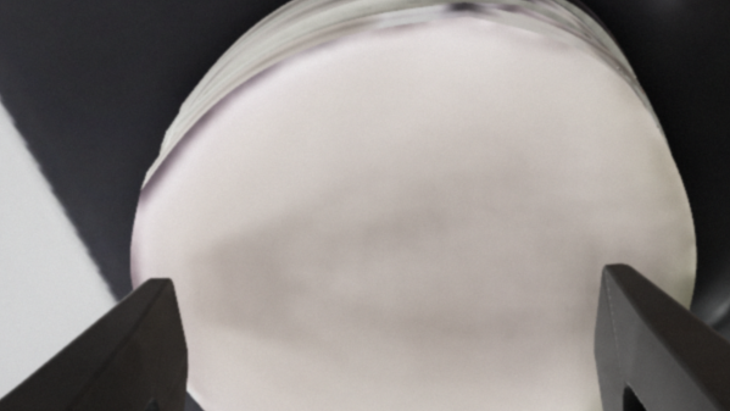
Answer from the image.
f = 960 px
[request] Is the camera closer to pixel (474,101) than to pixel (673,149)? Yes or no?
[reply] Yes.
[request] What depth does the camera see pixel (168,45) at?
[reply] Roughly 126 mm.
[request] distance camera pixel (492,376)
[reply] Roughly 133 mm.
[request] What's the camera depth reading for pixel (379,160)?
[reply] Roughly 112 mm.
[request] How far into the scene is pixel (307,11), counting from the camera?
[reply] Roughly 112 mm.
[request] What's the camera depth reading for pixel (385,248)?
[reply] Roughly 120 mm.
